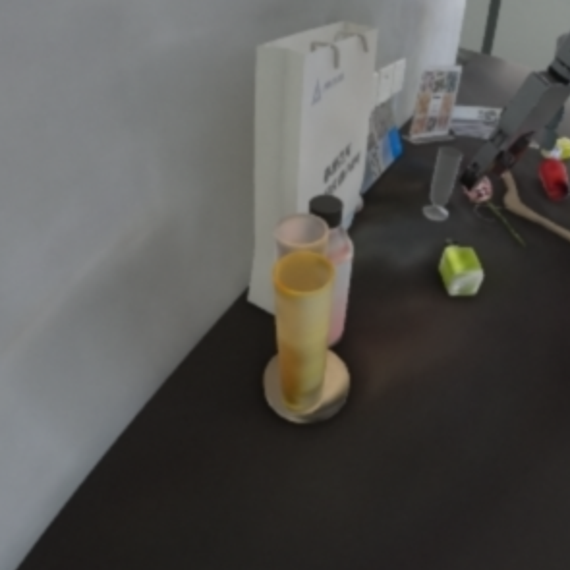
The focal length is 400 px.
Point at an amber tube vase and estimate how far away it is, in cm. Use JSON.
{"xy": [315, 277], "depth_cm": 34.5}
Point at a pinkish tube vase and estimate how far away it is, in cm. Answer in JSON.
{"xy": [306, 238], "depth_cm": 38.5}
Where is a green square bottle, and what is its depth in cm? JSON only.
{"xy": [458, 269], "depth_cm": 58.4}
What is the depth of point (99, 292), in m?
0.336
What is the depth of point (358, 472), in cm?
41.9
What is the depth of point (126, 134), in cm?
29.4
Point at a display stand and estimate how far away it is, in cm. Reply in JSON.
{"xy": [441, 103], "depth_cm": 96.4}
